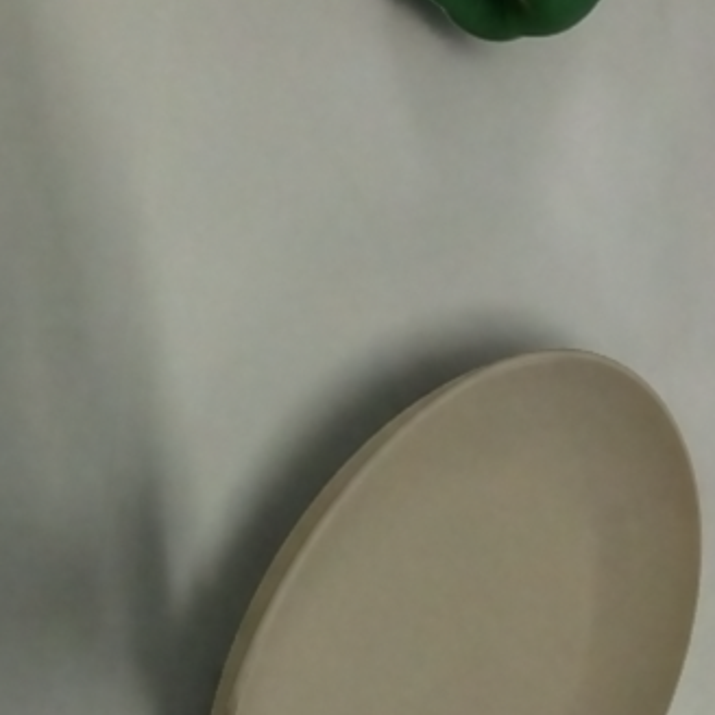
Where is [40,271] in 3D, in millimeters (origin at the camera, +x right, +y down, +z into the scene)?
(-65, -20, 163)

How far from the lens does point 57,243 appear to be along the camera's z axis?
16.5 cm

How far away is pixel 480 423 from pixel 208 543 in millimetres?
91

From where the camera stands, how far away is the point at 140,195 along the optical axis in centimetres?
17.6

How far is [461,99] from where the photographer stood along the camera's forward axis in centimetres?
23.6

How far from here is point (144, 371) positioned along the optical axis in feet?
0.59

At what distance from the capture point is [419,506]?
231 millimetres

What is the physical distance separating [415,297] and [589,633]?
15.9 cm

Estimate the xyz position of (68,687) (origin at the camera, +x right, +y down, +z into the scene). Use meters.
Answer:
(-0.067, 0.077, 0.173)

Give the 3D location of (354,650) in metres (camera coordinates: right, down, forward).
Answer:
(0.000, 0.082, 0.221)

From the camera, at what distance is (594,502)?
288 mm

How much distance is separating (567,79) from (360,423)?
14.3cm

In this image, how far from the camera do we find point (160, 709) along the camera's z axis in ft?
0.62

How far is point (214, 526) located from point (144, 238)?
0.234 ft

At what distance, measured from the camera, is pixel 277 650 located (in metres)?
0.20

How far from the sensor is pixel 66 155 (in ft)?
0.54

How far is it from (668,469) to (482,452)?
0.09 meters
